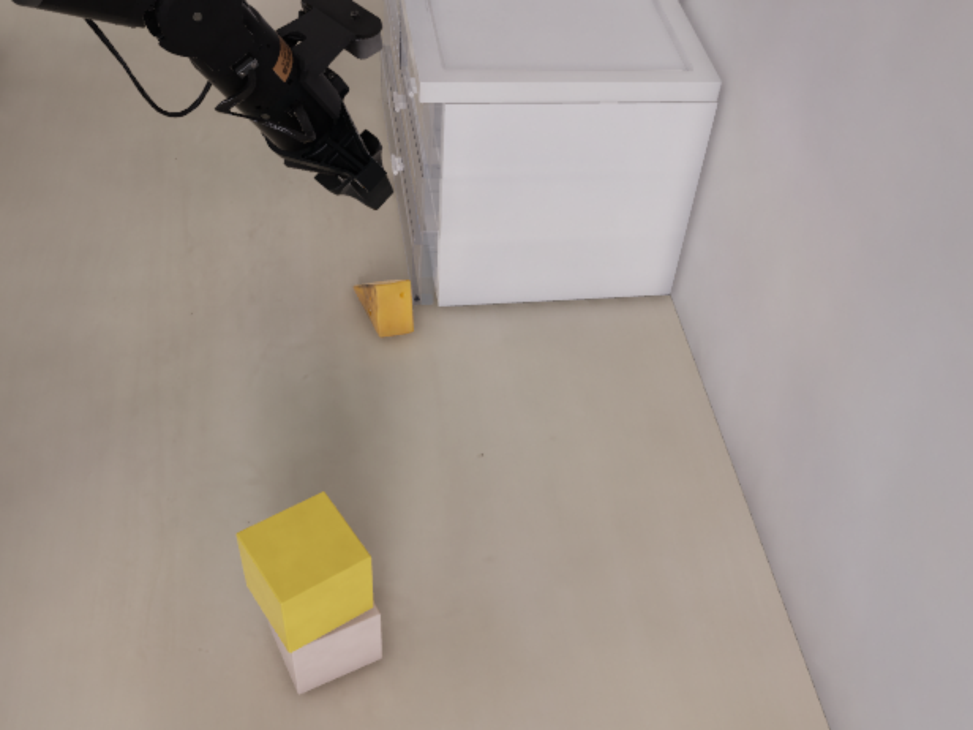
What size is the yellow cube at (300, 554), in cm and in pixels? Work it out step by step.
True size ≈ 8.3 cm
Opposite edges: (277, 513), (339, 625)
Size in the image = √((339 − 277)² + (625 − 513)²) = 128 px
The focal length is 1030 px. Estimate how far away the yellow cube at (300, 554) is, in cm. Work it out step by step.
Distance = focal length × true size ÷ size in the image = 1030 × 8.3 ÷ 128 = 66.8 cm
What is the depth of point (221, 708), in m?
0.677
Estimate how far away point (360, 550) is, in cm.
63.3
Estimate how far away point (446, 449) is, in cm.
84.8
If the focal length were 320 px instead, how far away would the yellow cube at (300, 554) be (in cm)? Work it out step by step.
Distance = focal length × true size ÷ size in the image = 320 × 8.3 ÷ 128 = 20.8 cm
